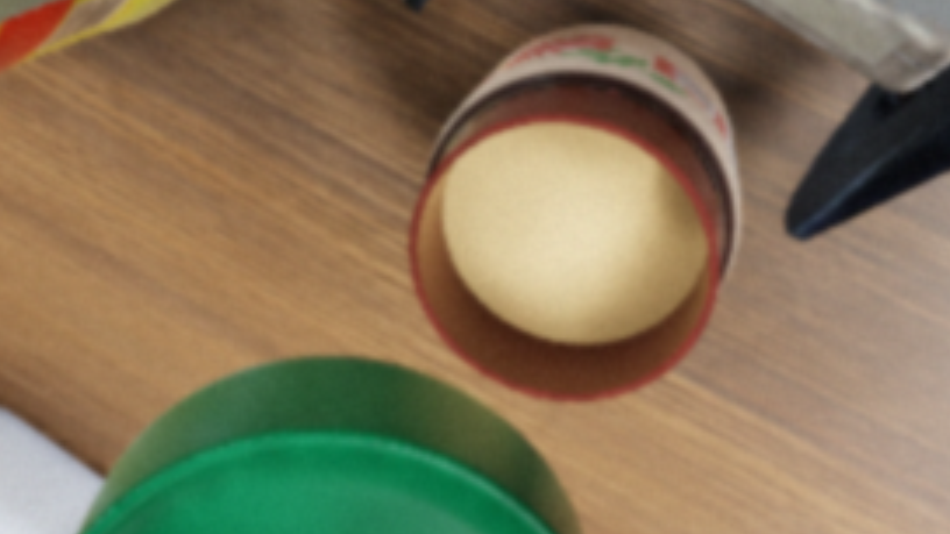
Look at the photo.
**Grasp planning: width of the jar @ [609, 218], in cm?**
~6.6 centimeters

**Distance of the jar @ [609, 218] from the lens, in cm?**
~23.8 centimeters

